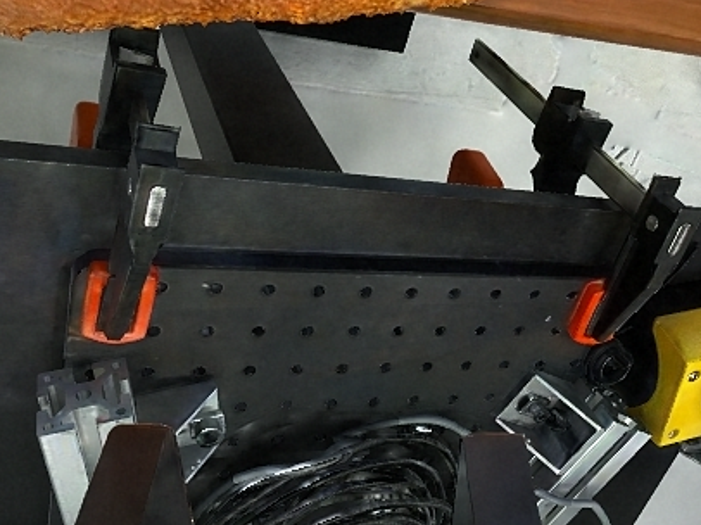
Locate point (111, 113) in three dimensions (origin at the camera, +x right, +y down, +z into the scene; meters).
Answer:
(-0.107, -0.067, 0.361)

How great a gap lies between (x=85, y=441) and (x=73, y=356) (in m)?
0.038

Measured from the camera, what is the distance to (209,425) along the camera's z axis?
398mm

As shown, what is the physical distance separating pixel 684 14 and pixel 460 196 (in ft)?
0.436

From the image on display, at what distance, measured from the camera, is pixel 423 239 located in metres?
0.411

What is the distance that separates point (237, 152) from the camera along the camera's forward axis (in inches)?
22.02

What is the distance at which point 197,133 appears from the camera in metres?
0.667

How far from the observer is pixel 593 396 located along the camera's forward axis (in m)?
0.485

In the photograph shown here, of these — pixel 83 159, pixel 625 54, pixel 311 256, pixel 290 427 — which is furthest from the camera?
pixel 625 54

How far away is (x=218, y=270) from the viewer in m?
0.369

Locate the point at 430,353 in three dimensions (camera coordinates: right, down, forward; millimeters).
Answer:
(44, 50, 443)

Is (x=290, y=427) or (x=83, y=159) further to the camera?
(x=290, y=427)

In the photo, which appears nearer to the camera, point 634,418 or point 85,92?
point 634,418

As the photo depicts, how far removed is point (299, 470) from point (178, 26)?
50.7 cm

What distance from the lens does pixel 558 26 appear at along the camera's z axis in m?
0.310

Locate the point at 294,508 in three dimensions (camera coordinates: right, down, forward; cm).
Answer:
(-3.0, 13.0, 43.2)

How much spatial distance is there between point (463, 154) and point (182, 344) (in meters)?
0.293

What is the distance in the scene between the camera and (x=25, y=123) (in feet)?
3.354

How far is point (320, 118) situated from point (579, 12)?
2.797 feet

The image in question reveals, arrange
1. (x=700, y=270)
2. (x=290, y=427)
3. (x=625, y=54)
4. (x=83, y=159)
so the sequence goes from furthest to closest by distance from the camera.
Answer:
1. (x=625, y=54)
2. (x=700, y=270)
3. (x=290, y=427)
4. (x=83, y=159)

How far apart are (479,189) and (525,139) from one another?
898 millimetres

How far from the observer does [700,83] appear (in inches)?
51.86

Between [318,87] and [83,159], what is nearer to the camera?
[83,159]
